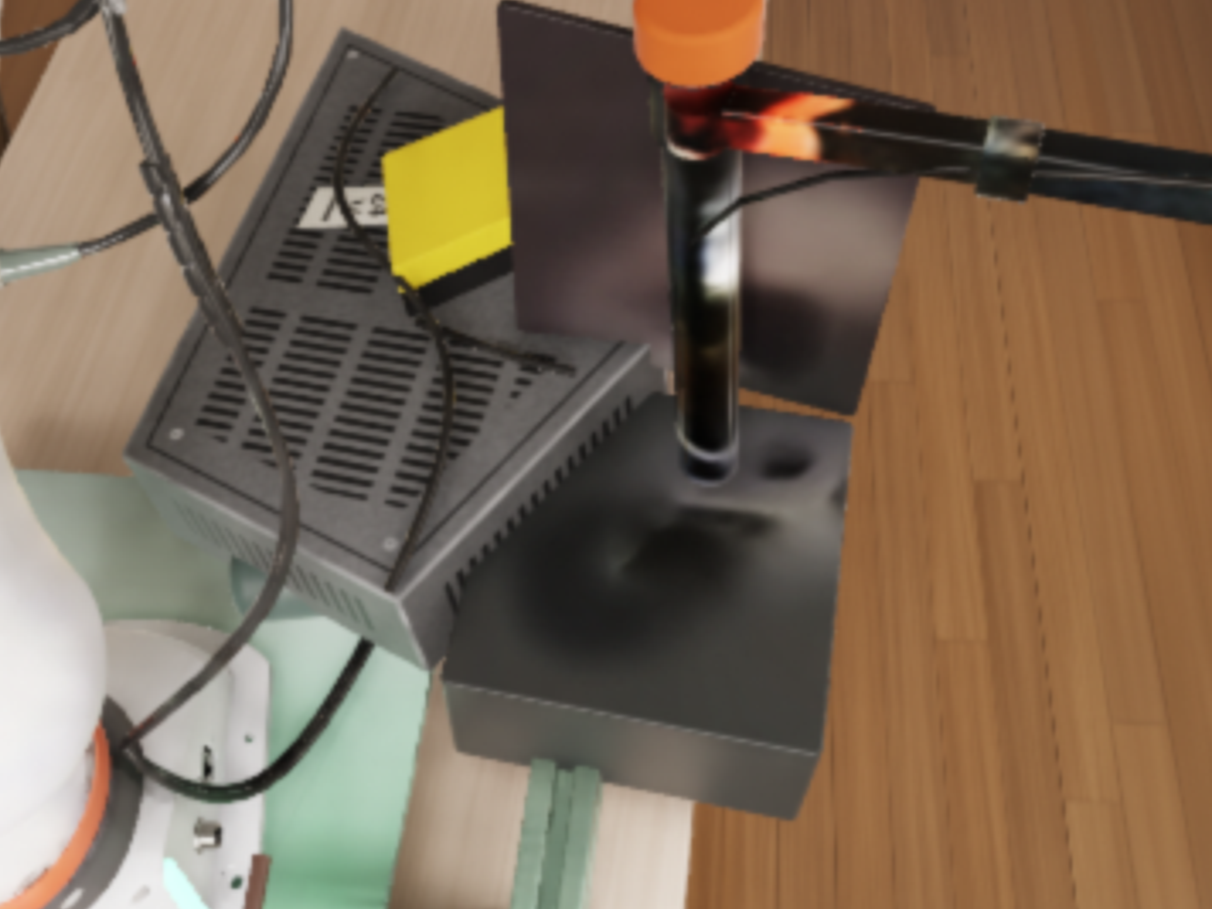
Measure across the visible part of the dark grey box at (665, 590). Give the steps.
Physical size: about 18.3 cm
Edges: (487, 554), (834, 624)
Size in the image = sqrt((834 - 487)^2 + (624 - 554)^2) = 354 px
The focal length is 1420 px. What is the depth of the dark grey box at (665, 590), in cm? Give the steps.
Distance = focal length * physical size / size in the image = 1420 * 18.3 / 354 = 73.4 cm
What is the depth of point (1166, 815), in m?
1.43
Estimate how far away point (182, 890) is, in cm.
69.0
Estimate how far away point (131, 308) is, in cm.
107.1
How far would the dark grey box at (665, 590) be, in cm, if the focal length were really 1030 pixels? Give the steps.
Distance = focal length * physical size / size in the image = 1030 * 18.3 / 354 = 53.2 cm
